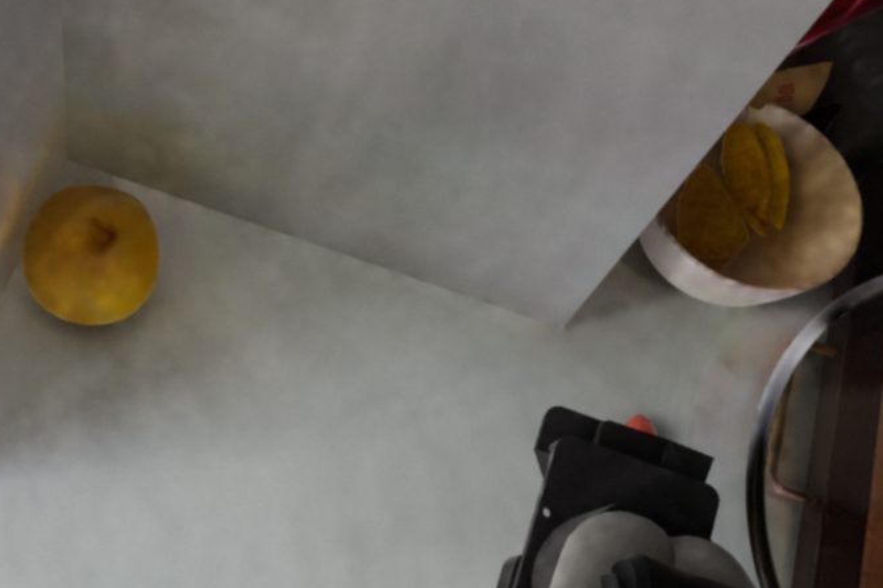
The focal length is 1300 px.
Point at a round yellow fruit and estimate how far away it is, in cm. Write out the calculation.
Pixel: (91, 266)
Opposite edges: (90, 184), (90, 324)
Apparent size = 324 - 184 = 140 px
True size ≈ 7.8 cm
Distance = focal length × true size / apparent size = 1300 × 7.8 / 140 = 72.4 cm
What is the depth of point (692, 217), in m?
0.778
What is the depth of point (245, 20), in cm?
62.3
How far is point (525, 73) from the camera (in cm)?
59.0
